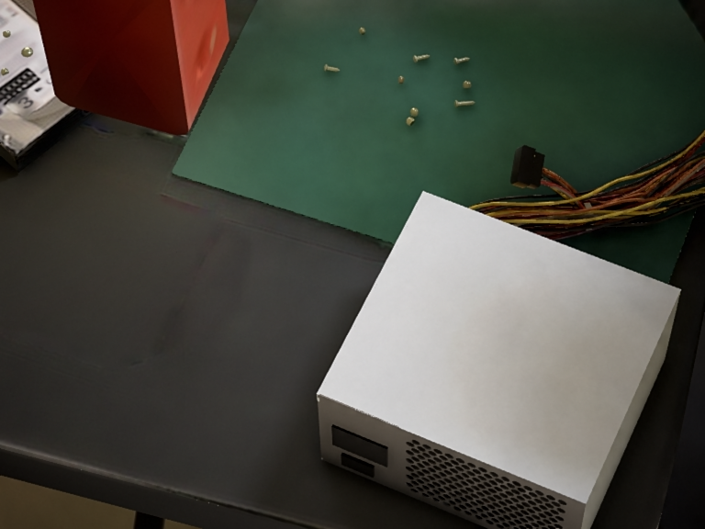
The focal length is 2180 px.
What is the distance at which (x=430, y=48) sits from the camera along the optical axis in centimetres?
132.2

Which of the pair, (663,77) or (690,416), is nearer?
(663,77)

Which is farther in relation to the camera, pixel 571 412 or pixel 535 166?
pixel 535 166

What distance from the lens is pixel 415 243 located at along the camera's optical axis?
3.818ft

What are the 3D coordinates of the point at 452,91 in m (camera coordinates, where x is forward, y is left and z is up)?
(1.306, -0.060, 0.104)

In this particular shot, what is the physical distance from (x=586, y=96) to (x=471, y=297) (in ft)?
0.687

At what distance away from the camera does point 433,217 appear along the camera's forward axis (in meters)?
1.172

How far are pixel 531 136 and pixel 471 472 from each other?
0.251 m

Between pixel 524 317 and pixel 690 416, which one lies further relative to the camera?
pixel 690 416

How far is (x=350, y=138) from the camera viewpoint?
1.290 metres

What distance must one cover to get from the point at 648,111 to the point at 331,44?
195 mm

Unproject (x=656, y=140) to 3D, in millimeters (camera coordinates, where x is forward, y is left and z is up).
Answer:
(1286, -179, 73)

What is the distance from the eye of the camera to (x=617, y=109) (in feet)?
4.258

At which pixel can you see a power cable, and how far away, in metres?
[700, 140], 1.254 metres

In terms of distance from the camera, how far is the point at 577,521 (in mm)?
1108

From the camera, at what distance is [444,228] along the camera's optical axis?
116.8 centimetres

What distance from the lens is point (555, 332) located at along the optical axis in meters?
1.136

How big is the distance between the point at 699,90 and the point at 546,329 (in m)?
0.241
